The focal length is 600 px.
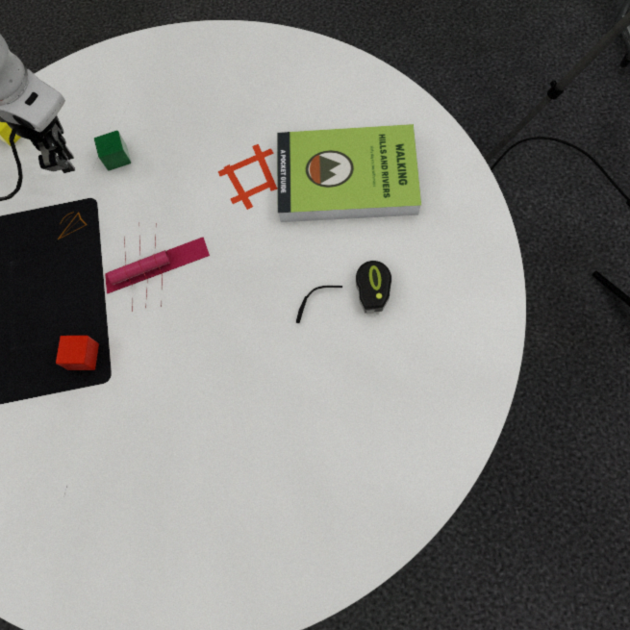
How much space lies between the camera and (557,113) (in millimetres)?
2048

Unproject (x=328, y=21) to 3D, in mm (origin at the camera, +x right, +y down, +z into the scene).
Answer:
(51, -1107, 2238)

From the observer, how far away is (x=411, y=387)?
998mm

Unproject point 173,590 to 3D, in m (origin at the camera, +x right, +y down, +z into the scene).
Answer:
(-0.214, 0.415, 0.920)

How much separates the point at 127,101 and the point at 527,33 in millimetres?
1603

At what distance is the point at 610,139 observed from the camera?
2002 millimetres

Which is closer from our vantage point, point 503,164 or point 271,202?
point 271,202

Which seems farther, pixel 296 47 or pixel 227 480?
pixel 296 47

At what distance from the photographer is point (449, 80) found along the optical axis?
2.118m

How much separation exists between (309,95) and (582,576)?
4.517ft

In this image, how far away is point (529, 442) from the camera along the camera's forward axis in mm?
1705

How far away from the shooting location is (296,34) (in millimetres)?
1253

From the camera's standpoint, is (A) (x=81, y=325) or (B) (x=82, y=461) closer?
(B) (x=82, y=461)

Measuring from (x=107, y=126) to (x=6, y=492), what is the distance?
0.714 metres

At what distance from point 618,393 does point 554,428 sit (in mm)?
214

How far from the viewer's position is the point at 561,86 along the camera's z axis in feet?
5.222

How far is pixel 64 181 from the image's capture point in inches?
46.00
